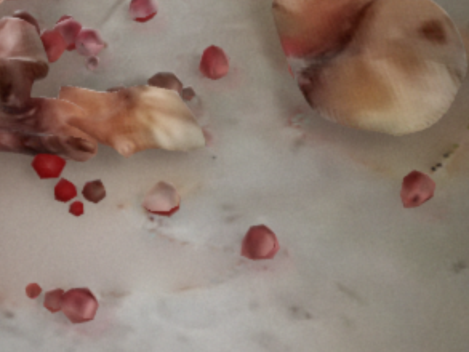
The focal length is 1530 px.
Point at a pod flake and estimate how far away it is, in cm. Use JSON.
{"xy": [143, 112], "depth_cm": 21.0}
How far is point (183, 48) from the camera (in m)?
0.23
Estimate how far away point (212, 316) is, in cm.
19.7
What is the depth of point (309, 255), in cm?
20.1
